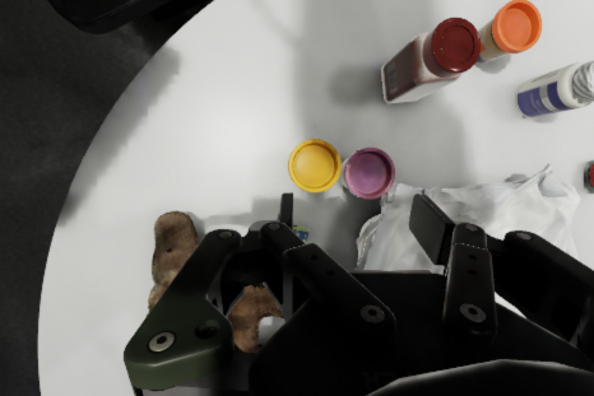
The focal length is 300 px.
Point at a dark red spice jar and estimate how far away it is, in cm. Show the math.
Pixel: (402, 84)
Endpoints: (397, 53), (428, 94)
Size in pixels = √((428 - 397)² + (94 - 53)²) = 51 px
Physical size ≈ 5.1 cm
Distance = focal length · physical size / size in pixels = 300 · 5.1 / 51 = 30.0 cm
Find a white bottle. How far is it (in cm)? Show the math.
Pixel: (548, 91)
Endpoints: (547, 72), (555, 113)
Size in pixels = √((555 - 547)² + (113 - 72)²) = 42 px
Physical size ≈ 4.5 cm
Distance = focal length · physical size / size in pixels = 300 · 4.5 / 42 = 32.1 cm
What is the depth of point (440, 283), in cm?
9.5
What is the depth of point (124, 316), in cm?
32.0
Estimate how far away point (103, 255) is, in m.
0.313
